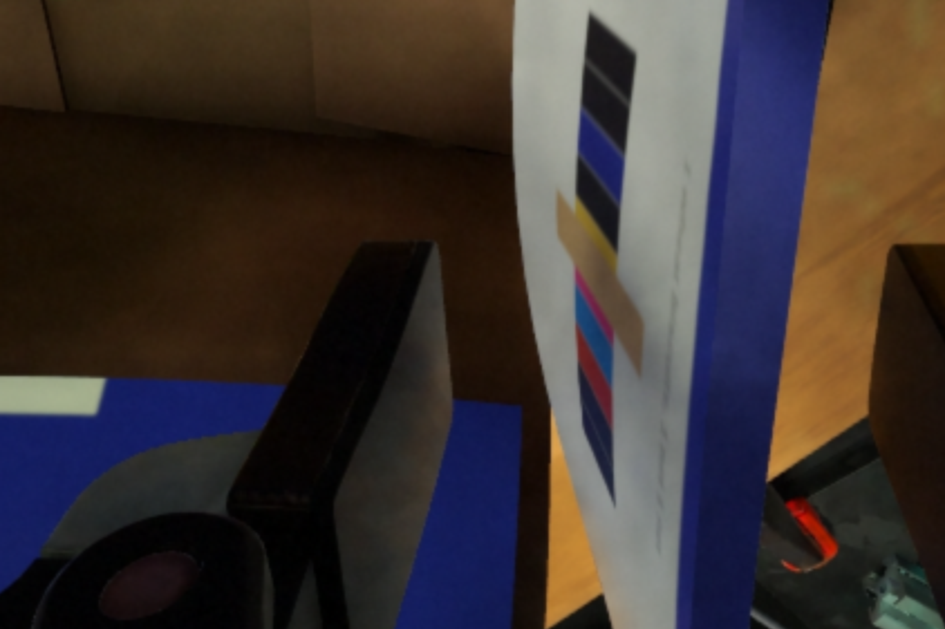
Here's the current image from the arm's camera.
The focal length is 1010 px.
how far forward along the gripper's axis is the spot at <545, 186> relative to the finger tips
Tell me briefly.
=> Still 0.9 in.
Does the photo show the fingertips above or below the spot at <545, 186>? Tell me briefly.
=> The fingertips appear below the spot at <545, 186> in the photo.
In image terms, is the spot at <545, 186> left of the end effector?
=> yes
